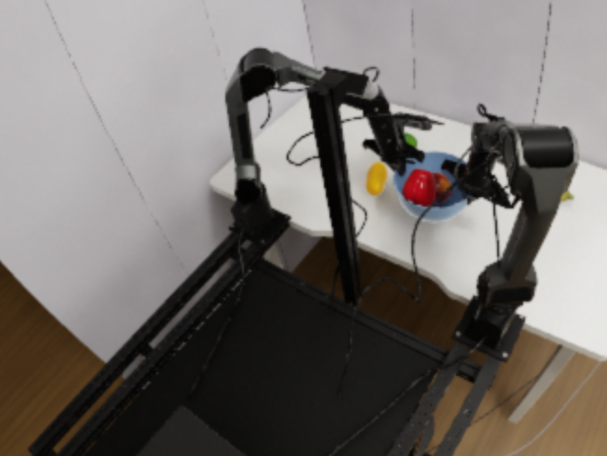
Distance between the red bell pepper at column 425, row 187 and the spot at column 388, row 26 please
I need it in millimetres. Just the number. 591
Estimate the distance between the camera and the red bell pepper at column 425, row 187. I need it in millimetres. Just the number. 975
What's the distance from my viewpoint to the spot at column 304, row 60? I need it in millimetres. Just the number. 1495
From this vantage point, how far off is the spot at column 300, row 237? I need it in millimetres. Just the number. 1936
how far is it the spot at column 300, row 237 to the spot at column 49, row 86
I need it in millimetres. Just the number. 1285
